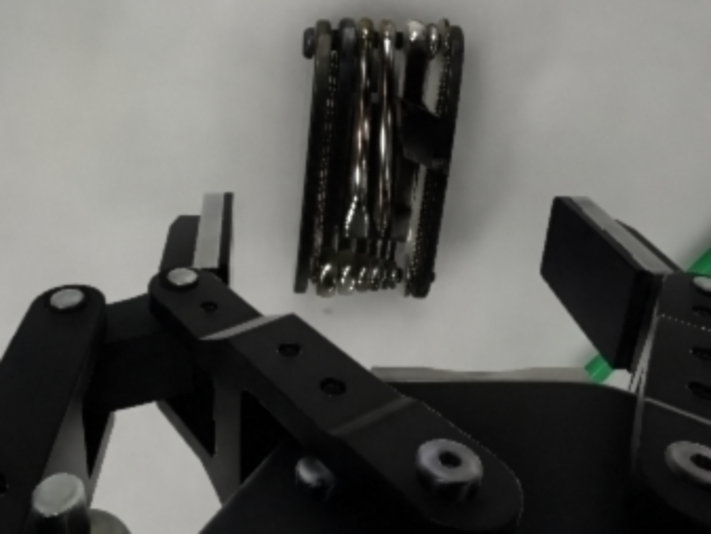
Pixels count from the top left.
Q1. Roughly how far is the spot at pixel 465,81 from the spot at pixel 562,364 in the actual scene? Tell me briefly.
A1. ~12.3 cm

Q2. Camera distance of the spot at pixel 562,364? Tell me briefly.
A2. 28.3 cm.

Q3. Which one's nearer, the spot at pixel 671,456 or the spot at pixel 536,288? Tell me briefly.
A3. The spot at pixel 671,456 sits closer.

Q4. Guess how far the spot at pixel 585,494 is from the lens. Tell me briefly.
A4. It's roughly 8.4 cm from the lens.

